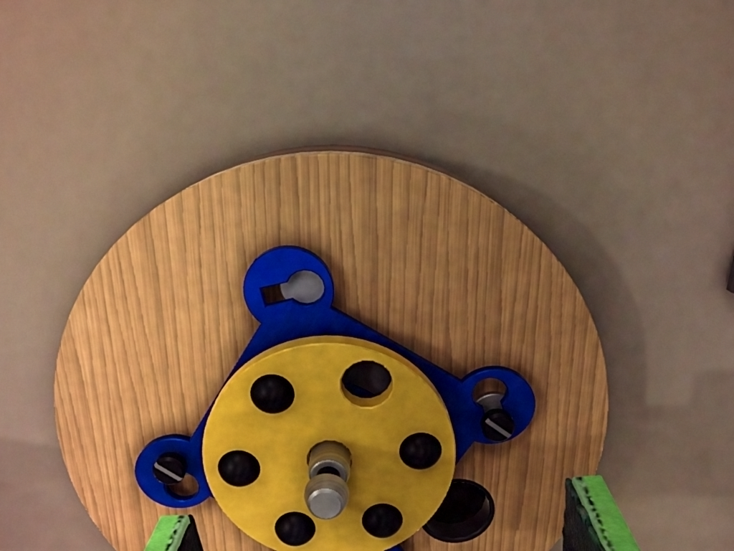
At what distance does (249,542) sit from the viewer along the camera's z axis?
20.3 centimetres

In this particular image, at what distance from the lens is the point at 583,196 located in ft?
0.646

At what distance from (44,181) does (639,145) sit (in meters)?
0.193

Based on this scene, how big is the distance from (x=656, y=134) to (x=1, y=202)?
0.702ft

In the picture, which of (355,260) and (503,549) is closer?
(355,260)

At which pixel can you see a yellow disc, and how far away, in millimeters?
[260,478], 178 millimeters

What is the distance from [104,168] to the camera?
192mm

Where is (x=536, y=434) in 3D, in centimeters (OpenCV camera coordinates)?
(5.5, 5.1, 19.2)

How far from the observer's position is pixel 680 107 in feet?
0.619

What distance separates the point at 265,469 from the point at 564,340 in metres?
0.098

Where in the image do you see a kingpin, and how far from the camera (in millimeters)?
[331, 468], 167 millimeters

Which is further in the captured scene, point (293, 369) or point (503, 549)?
point (503, 549)

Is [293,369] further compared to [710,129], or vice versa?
[710,129]

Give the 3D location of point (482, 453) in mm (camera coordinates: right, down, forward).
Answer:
(37, 58, 194)

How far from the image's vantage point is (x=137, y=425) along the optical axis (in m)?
0.189

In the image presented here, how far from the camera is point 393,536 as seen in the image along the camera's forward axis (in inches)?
7.28

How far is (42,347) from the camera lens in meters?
0.211

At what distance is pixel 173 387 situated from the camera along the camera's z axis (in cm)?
18.5
